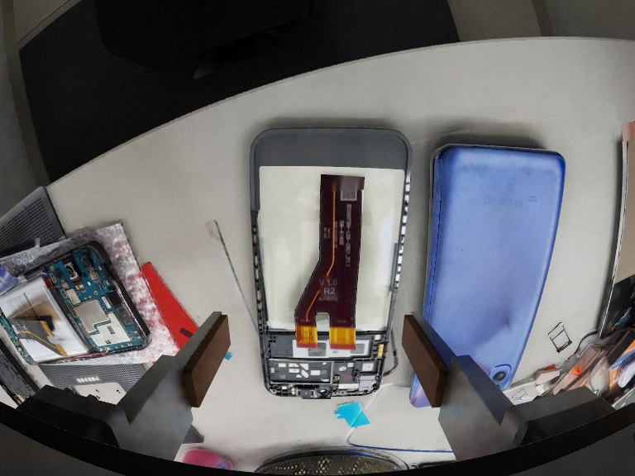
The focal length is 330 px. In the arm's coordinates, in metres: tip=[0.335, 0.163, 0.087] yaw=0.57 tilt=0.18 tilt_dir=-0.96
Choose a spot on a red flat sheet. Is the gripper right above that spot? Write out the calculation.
Red flat sheet: at (159, 294)
Going straight down, the gripper lands at: (315, 301)
Error right in the image ~ -0.091 m
Error up in the image ~ -0.006 m, ignoring height (the point only appears above the landing spot because of the viewpoint)
Image right, in the arm's axes = (cos(yaw), sin(yaw)) = (cos(0.57), sin(0.57)) = (0.842, 0.540)
Image up, in the arm's axes = (-sin(yaw), cos(yaw)) = (-0.540, 0.842)
Move = error right * image right + error up * image up = -0.091 * (0.842, 0.540) + (-0.006) * (-0.540, 0.842) = (-0.073, -0.054) m
New position = tip + move = (0.335, 0.163) + (-0.073, -0.054) = (0.262, 0.109) m
Distance to move = sqrt((-0.073)**2 + (-0.054)**2) = 0.091 m
Lined up (within 0.02 m)? 0.091 >= 0.02, so no
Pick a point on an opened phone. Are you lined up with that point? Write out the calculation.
Opened phone: at (93, 322)
Going straight down, the gripper lands at: (315, 301)
Error right in the image ~ -0.141 m
Error up in the image ~ -0.024 m
Image right, in the arm's axes = (cos(yaw), sin(yaw)) = (cos(0.57), sin(0.57)) = (0.842, 0.540)
Image up, in the arm's axes = (-sin(yaw), cos(yaw)) = (-0.540, 0.842)
Move = error right * image right + error up * image up = -0.141 * (0.842, 0.540) + (-0.024) * (-0.540, 0.842) = (-0.106, -0.096) m
New position = tip + move = (0.335, 0.163) + (-0.106, -0.096) = (0.229, 0.067) m
Distance to move = sqrt((-0.106)**2 + (-0.096)**2) = 0.143 m
Lined up (within 0.02 m)? 0.143 >= 0.02, so no
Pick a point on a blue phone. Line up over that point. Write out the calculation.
Blue phone: at (489, 312)
Going straight down, the gripper lands at: (315, 301)
Error right in the image ~ 0.094 m
Error up in the image ~ -0.008 m
Image right, in the arm's axes = (cos(yaw), sin(yaw)) = (cos(0.57), sin(0.57)) = (0.842, 0.540)
Image up, in the arm's axes = (-sin(yaw), cos(yaw)) = (-0.540, 0.842)
Move = error right * image right + error up * image up = 0.094 * (0.842, 0.540) + (-0.008) * (-0.540, 0.842) = (0.083, 0.044) m
New position = tip + move = (0.335, 0.163) + (0.083, 0.044) = (0.418, 0.207) m
Distance to move = sqrt(0.083**2 + 0.044**2) = 0.094 m
Already lined up (within 0.02 m)? 0.094 >= 0.02, so no
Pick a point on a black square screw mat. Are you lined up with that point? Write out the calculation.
Black square screw mat: at (15, 227)
Going straight down, the gripper lands at: (315, 301)
Error right in the image ~ -0.207 m
Error up in the image ~ 0.038 m
Image right, in the arm's axes = (cos(yaw), sin(yaw)) = (cos(0.57), sin(0.57)) = (0.842, 0.540)
Image up, in the arm's axes = (-sin(yaw), cos(yaw)) = (-0.540, 0.842)
Move = error right * image right + error up * image up = -0.207 * (0.842, 0.540) + 0.038 * (-0.540, 0.842) = (-0.195, -0.080) m
New position = tip + move = (0.335, 0.163) + (-0.195, -0.080) = (0.140, 0.083) m
Distance to move = sqrt((-0.195)**2 + (-0.080)**2) = 0.211 m
Lined up (within 0.02 m)? 0.211 >= 0.02, so no
